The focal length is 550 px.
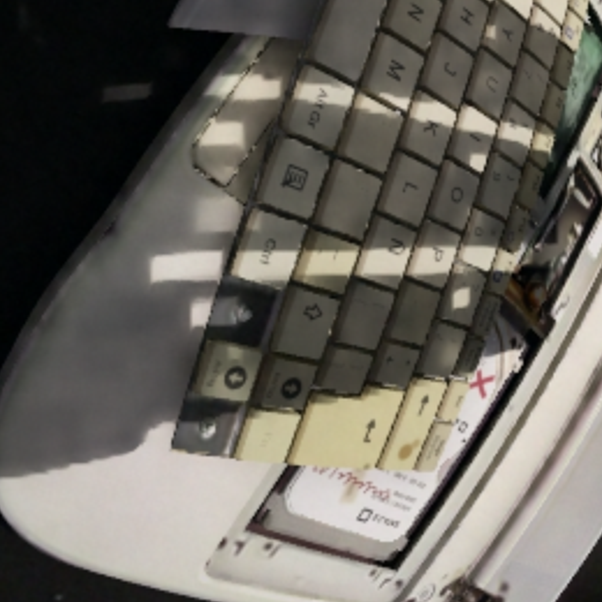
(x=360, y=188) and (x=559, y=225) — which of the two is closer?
(x=360, y=188)

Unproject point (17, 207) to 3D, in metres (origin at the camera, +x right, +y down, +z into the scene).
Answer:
(-0.066, -0.022, 0.117)

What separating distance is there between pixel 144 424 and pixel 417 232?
85mm

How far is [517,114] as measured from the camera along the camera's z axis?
0.149 meters

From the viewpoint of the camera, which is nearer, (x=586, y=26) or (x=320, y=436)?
(x=320, y=436)

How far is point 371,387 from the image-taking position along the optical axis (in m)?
0.149

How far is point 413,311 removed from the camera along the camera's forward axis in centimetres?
14.9

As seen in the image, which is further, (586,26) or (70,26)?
(586,26)

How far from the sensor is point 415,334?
15.1cm

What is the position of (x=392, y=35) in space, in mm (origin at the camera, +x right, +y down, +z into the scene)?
(23, -66, 126)

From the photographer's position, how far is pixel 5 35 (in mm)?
104

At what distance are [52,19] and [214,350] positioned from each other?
8.7 cm

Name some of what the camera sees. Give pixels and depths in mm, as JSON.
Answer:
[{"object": "cream laptop keyboard", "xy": [452, 186], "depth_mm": 144}]

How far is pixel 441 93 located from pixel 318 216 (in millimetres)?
48

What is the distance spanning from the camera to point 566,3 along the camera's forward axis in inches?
5.85

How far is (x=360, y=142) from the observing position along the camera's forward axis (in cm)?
12.7

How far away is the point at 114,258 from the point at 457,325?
4.01 inches

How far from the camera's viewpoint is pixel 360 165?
131mm
